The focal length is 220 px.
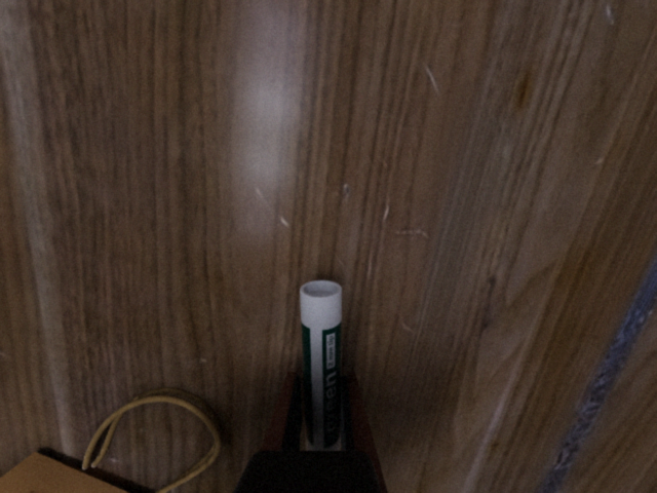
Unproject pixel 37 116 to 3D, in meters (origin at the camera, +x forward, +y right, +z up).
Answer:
(0.092, -0.122, 0.054)

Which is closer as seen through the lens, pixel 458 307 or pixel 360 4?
pixel 360 4

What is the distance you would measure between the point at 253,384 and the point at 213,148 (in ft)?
0.44

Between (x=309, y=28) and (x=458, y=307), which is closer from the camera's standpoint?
(x=309, y=28)

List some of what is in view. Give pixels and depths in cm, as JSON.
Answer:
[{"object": "brown paper bag", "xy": [41, 472], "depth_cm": 13.1}]

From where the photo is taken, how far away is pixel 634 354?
6.30 inches

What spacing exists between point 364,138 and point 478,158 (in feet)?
0.20

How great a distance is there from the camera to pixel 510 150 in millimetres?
115

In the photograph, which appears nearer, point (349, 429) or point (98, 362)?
point (349, 429)

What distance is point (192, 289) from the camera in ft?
0.38

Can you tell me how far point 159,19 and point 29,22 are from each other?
0.05 m

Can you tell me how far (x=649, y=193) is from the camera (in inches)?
5.06

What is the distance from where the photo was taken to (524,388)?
0.16 meters

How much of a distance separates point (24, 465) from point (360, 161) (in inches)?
10.24

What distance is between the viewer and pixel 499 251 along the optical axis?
12.9 centimetres

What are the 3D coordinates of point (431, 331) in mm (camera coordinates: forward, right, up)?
(138, 65, -53)

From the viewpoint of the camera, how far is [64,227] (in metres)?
0.10

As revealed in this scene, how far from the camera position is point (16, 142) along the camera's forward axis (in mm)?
94
